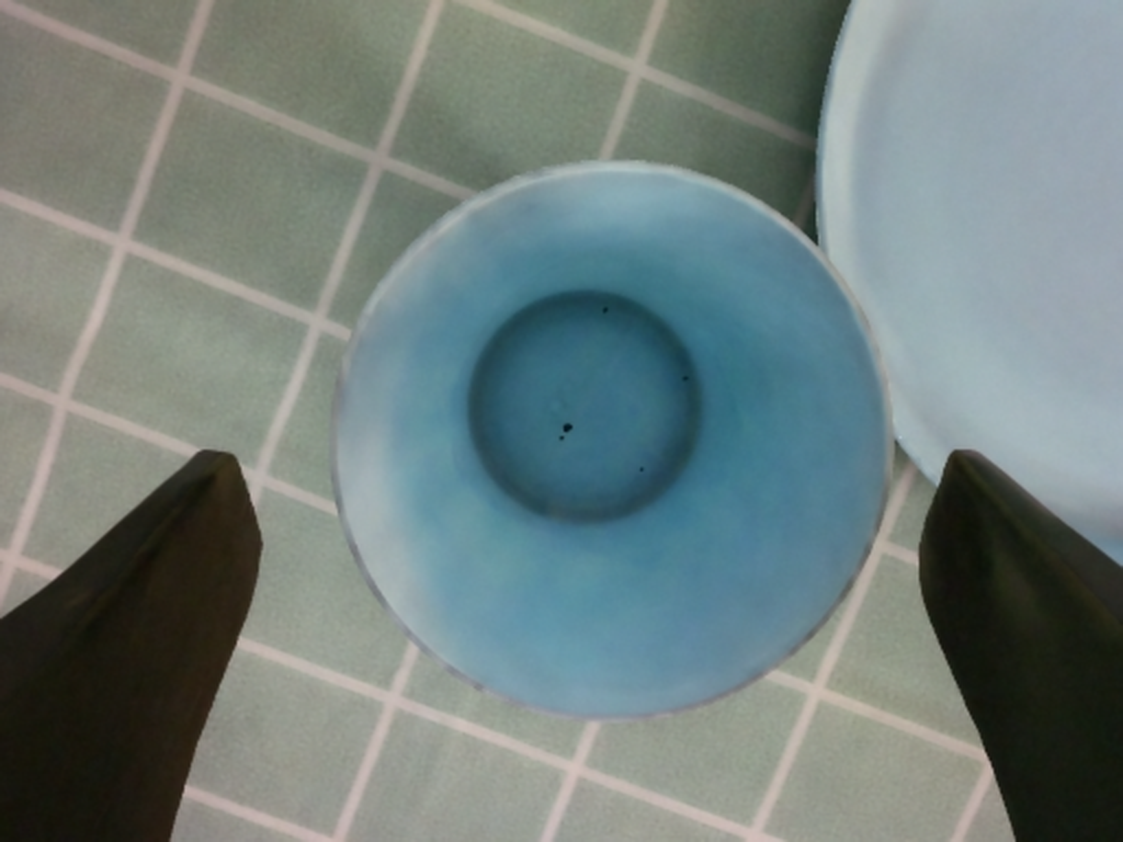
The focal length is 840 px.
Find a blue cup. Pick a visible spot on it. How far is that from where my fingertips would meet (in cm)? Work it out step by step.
Where the fingertips would meet: at (586, 489), depth: about 12.6 cm
Blue cup: at (681, 463), depth: about 19.0 cm
Forward = object depth - fingertip depth = 19.0 - 12.6 = 6.4 cm
Right of the fingertips: about 2.3 cm
Down from the fingertips: about -0.1 cm
Distance = sqrt(forward^2 + right^2 + down^2) = sqrt(6.4^2 + 2.3^2 + (-0.1)^2) = 6.8 cm
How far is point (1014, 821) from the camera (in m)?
0.103
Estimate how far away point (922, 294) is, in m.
0.187
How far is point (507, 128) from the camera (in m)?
0.187
